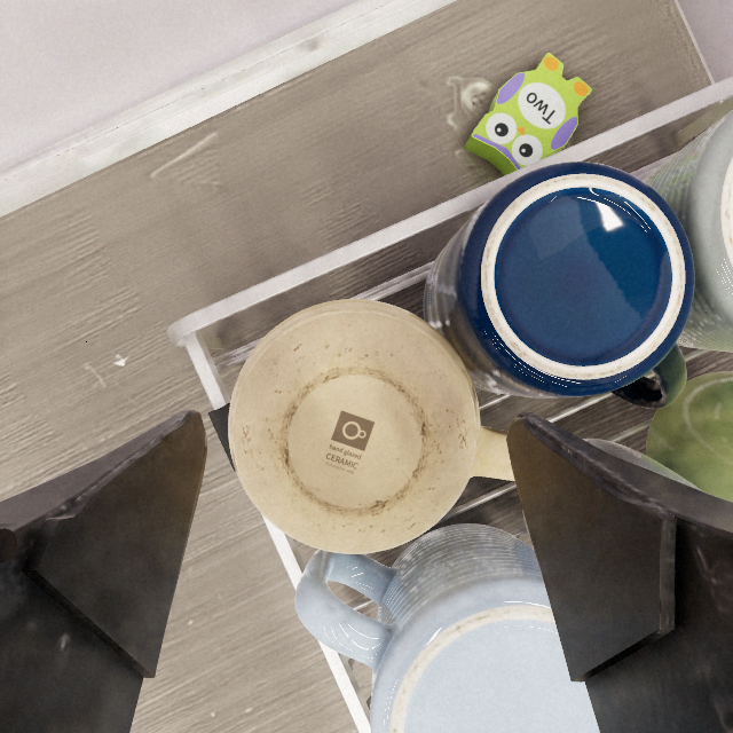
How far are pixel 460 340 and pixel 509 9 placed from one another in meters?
0.235

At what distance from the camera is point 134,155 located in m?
0.299

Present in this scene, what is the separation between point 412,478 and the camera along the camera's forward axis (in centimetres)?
17.0

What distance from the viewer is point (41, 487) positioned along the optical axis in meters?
0.090

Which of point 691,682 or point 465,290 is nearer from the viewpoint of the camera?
point 691,682

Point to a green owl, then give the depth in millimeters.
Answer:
(511, 133), 286 millimeters

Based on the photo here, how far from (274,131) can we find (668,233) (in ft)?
0.733

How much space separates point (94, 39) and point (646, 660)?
1.108ft

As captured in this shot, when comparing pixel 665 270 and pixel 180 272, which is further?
pixel 180 272

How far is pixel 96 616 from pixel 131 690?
0.099 feet

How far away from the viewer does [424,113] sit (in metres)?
0.302

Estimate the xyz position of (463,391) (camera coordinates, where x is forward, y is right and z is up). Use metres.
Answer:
(0.185, 0.035, -0.009)

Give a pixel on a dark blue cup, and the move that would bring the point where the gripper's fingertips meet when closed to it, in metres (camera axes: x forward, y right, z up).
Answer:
[594,272], offset (0.034, 0.081, 0.044)

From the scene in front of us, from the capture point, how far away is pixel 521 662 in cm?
17.6

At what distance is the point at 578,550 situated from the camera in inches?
4.10

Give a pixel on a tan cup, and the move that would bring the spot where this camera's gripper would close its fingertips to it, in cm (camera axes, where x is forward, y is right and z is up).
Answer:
(316, 448), offset (2.9, -1.4, -1.6)

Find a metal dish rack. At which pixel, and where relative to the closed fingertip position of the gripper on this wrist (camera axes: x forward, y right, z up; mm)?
(203, 360), offset (92, -73, 15)

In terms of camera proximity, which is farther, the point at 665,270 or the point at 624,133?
the point at 624,133

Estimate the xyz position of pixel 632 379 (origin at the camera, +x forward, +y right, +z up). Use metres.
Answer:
(0.175, 0.092, -0.005)

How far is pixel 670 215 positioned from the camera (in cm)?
17.4

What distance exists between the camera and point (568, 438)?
0.119 meters
